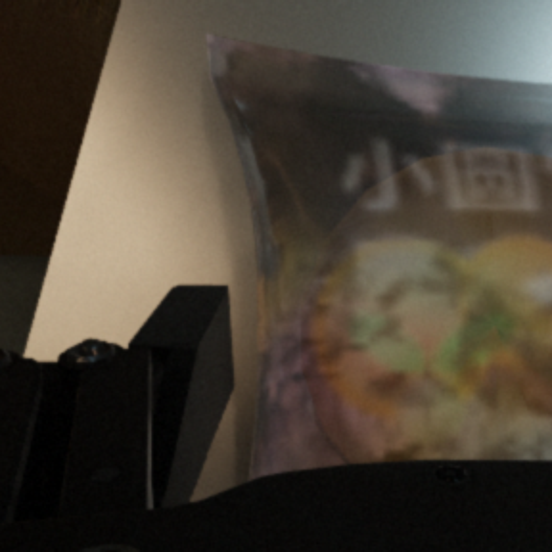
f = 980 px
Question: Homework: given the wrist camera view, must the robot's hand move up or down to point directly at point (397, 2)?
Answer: up

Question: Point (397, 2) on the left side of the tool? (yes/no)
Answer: yes

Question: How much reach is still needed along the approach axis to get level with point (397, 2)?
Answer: 5cm

